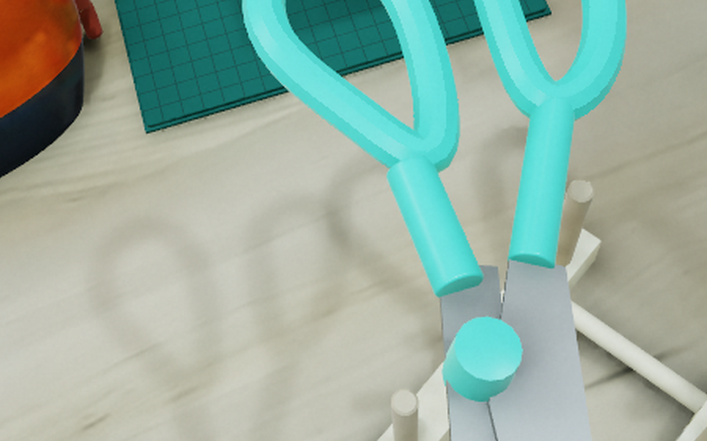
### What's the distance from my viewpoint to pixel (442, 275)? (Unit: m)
Roughly 0.206 m.

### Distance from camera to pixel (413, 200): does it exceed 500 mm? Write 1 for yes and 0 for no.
0

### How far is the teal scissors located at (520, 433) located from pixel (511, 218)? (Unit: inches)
Somewhere around 7.4 in.

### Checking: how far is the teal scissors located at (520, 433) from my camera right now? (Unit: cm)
Looks like 19.7 cm.

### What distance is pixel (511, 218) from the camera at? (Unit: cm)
Looks like 38.0 cm.

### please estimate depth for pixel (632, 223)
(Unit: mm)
About 376 mm from the camera.

